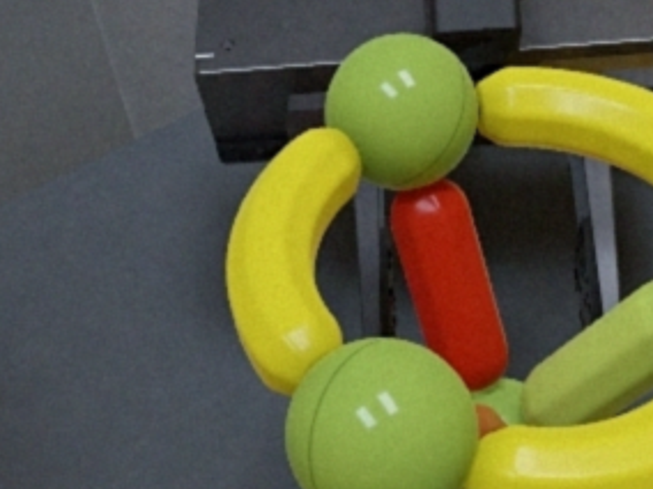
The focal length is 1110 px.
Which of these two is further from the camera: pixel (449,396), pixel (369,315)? Pixel (369,315)
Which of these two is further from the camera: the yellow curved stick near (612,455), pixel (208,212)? Pixel (208,212)
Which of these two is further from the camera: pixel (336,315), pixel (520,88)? Pixel (336,315)
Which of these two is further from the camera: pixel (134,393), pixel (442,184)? Pixel (134,393)
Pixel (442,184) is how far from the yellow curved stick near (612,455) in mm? Approximately 88mm
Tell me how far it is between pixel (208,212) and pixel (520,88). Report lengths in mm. Approximately 249mm
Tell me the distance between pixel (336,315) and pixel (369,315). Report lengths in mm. Approximately 135mm
